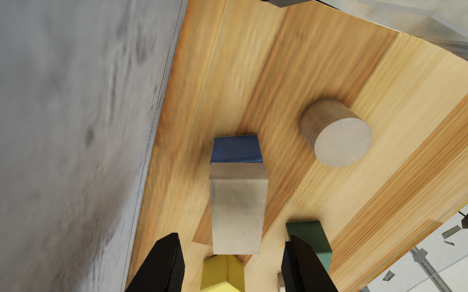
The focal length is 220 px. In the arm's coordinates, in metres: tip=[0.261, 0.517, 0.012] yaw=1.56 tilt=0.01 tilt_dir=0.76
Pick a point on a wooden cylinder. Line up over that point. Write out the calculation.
Wooden cylinder: pixel (329, 127)
Spot straight below the gripper: (233, 230)
Gap right in the picture ≈ 0.047 m
Gap up in the picture ≈ 0.059 m
Picture right, in the arm's axes = (cos(yaw), sin(yaw)) = (cos(1.56), sin(1.56)) = (0.011, 1.000)
Picture up, in the arm's axes = (-sin(yaw), cos(yaw)) = (-1.000, 0.011)
Move = gap right × picture right + gap up × picture up = 0.047 × (0.011, 1.000) + 0.059 × (-1.000, 0.011) = (-0.058, 0.048) m
Goal = tip + move = (0.261, 0.517) + (-0.058, 0.048) = (0.203, 0.565) m
Length of the move = √((-0.058)² + 0.048²) = 0.075 m
Lined up already (within 0.02 m)? 0.075 ≥ 0.02, so no
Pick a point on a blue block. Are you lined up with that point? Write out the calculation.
Blue block: pixel (231, 152)
Spot straight below the gripper: (233, 230)
Gap right in the picture ≈ 0.000 m
Gap up in the picture ≈ 0.038 m
Picture right, in the arm's axes = (cos(yaw), sin(yaw)) = (cos(1.56), sin(1.56)) = (0.011, 1.000)
Picture up, in the arm's axes = (-sin(yaw), cos(yaw)) = (-1.000, 0.011)
Move = gap right × picture right + gap up × picture up = 0.000 × (0.011, 1.000) + 0.038 × (-1.000, 0.011) = (-0.038, 0.000) m
Goal = tip + move = (0.261, 0.517) + (-0.038, 0.000) = (0.223, 0.517) m
Length of the move = √((-0.038)² + 0.000²) = 0.038 m
Lined up (within 0.02 m)? 0.038 ≥ 0.02, so no
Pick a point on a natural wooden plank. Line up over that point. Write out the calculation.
Natural wooden plank: pixel (244, 181)
Spot straight below the gripper: (233, 230)
Gap right in the picture ≈ 0.006 m
Gap up in the picture ≈ 0.036 m
Picture right, in the arm's axes = (cos(yaw), sin(yaw)) = (cos(1.56), sin(1.56)) = (0.011, 1.000)
Picture up, in the arm's axes = (-sin(yaw), cos(yaw)) = (-1.000, 0.011)
Move = gap right × picture right + gap up × picture up = 0.006 × (0.011, 1.000) + 0.036 × (-1.000, 0.011) = (-0.036, 0.006) m
Goal = tip + move = (0.261, 0.517) + (-0.036, 0.006) = (0.225, 0.523) m
Length of the move = √((-0.036)² + 0.006²) = 0.036 m
Lined up already (within 0.02 m)? 0.036 ≥ 0.02, so no
